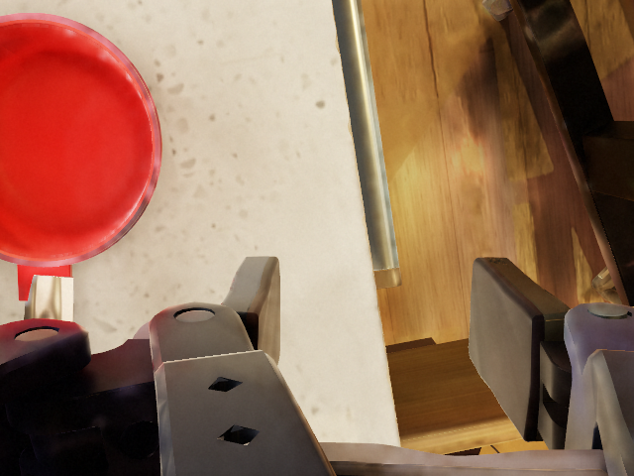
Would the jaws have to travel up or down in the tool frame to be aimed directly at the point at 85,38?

up

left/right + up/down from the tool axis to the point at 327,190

left: 0.8 centimeters and up: 1.3 centimeters

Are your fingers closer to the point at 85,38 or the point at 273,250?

the point at 273,250

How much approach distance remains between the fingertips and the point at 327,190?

7.4 centimeters

